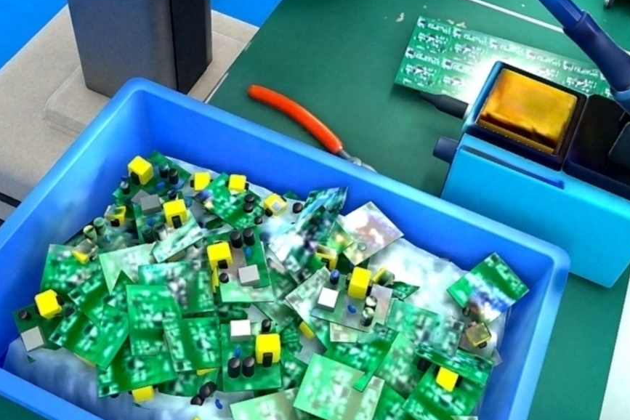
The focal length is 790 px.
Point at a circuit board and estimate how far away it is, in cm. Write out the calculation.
Position in the image: (260, 356)
Endpoints: (249, 319), (252, 390)
Apparent size = sqrt((252 - 249)**2 + (390 - 319)**2) = 71 px
True size ~ 4.6 cm
Distance = focal length * true size / apparent size = 790 * 4.6 / 71 = 51.2 cm
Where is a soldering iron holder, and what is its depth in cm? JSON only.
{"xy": [626, 134], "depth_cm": 54.6}
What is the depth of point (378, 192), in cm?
57.7
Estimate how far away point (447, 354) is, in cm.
50.7
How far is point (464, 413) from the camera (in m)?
0.486
